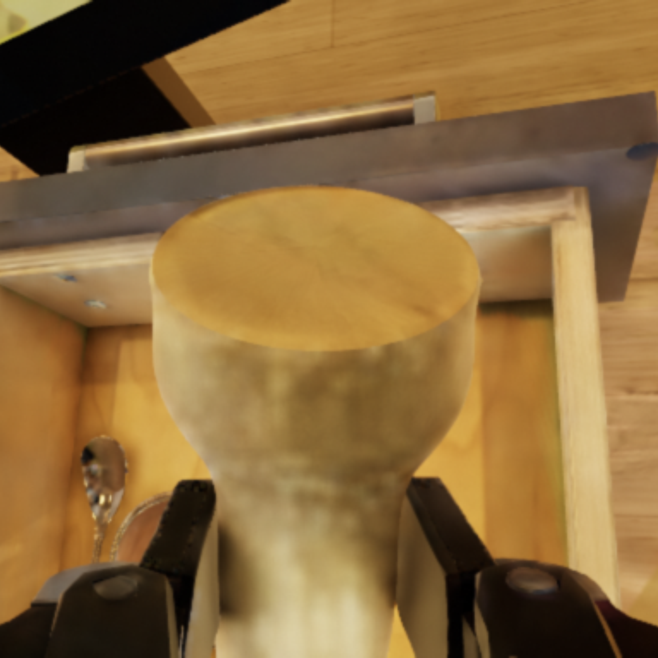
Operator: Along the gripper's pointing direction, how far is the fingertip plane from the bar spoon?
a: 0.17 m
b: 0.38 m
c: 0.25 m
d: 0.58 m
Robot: c: 0.25 m
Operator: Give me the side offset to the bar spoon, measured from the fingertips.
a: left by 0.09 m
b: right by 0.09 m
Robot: a: left by 0.09 m
